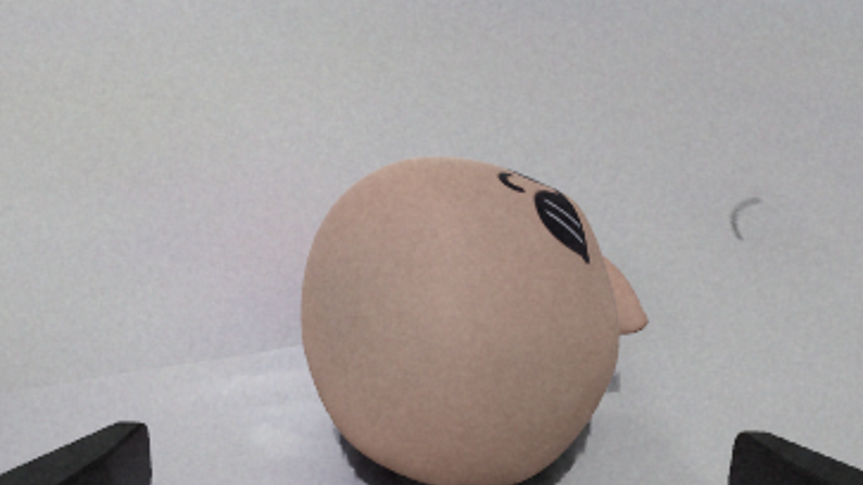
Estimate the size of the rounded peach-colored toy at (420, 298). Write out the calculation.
Real size ≈ 7.8 cm
Edge pixels: (314, 235), (598, 404)
Size in the image = sqrt((598 - 314)^2 + (404 - 235)^2) = 330 px
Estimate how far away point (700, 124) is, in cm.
37.0
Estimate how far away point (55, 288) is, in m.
0.257
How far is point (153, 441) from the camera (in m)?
0.205
